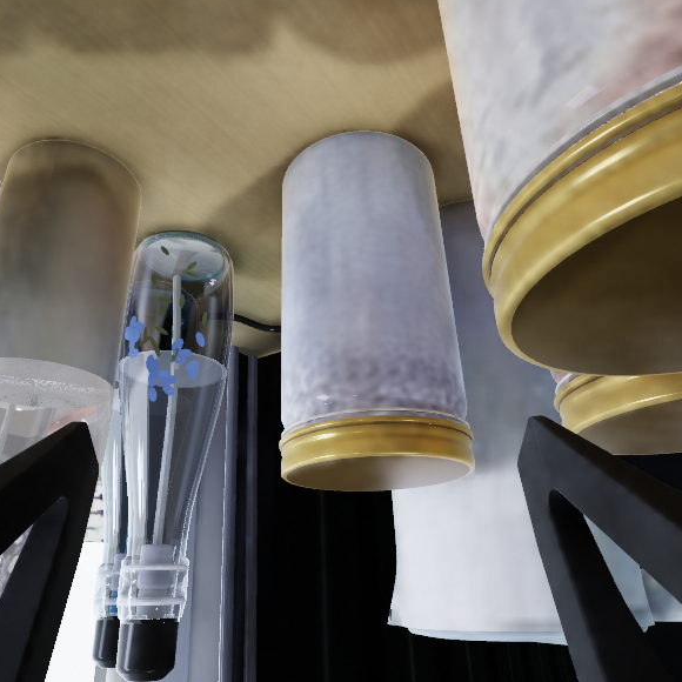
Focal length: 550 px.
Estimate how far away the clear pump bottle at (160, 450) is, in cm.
31.3
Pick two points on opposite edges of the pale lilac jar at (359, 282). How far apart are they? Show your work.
Actual span ≈ 8.2 cm
Edge pixels: (282, 286), (447, 278)
Span in pixels = √((447 − 282)² + (286 − 278)²) = 165 px
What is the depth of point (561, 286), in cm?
9.8
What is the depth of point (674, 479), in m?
1.39
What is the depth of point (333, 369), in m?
0.24
